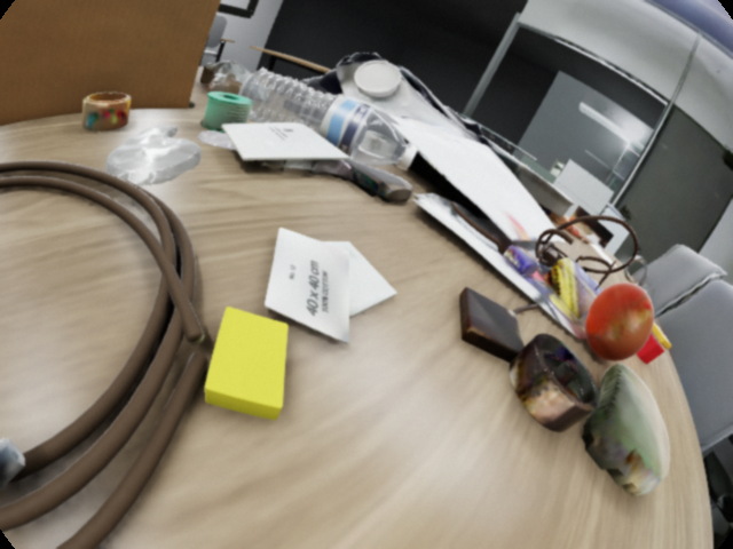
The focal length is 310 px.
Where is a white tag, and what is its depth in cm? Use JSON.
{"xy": [315, 293], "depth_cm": 12.7}
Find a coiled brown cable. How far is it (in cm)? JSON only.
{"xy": [183, 308], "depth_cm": 8.5}
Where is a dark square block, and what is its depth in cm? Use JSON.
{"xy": [483, 325], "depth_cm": 15.6}
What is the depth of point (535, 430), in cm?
12.0
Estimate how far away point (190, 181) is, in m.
0.164
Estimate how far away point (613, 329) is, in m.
0.182
